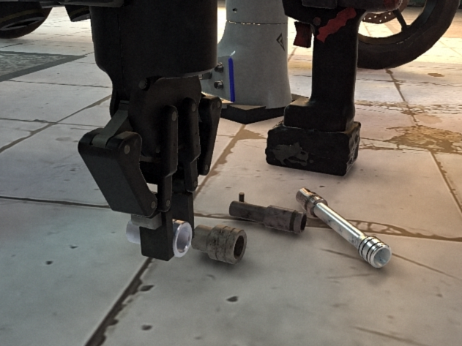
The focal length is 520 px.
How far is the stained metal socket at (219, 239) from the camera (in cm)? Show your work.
Actual size ≈ 3.1 cm
Edge pixels: (214, 259), (223, 225)
Apparent size = √((223 - 214)² + (259 - 225)²) = 35 px
Distance from the camera = focal length · actual size / apparent size = 520 · 3.1 / 35 = 46.1 cm
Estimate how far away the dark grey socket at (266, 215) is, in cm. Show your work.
Actual size ≈ 8.0 cm
Edge pixels: (229, 208), (306, 223)
Apparent size = √((306 - 229)² + (223 - 208)²) = 78 px
Distance from the camera = focal length · actual size / apparent size = 520 · 8.0 / 78 = 53.3 cm
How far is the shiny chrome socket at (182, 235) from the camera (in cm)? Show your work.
Actual size ≈ 2.6 cm
Edge pixels: (182, 220), (182, 255)
Apparent size = 255 - 220 = 35 px
Distance from the camera = focal length · actual size / apparent size = 520 · 2.6 / 35 = 38.6 cm
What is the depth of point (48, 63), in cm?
139.1
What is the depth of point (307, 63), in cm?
156.6
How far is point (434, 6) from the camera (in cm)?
142.2
